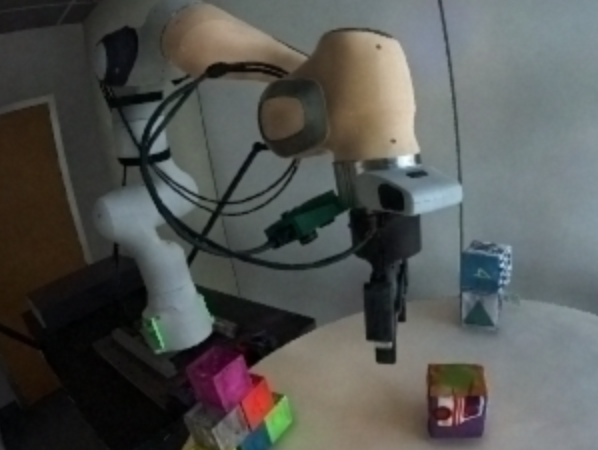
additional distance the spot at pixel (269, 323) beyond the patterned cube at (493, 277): 35.2 cm.
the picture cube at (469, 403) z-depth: 39.7 cm.
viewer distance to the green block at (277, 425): 48.9 cm.
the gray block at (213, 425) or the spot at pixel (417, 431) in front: The gray block at (213, 425).
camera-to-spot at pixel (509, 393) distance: 48.4 cm.
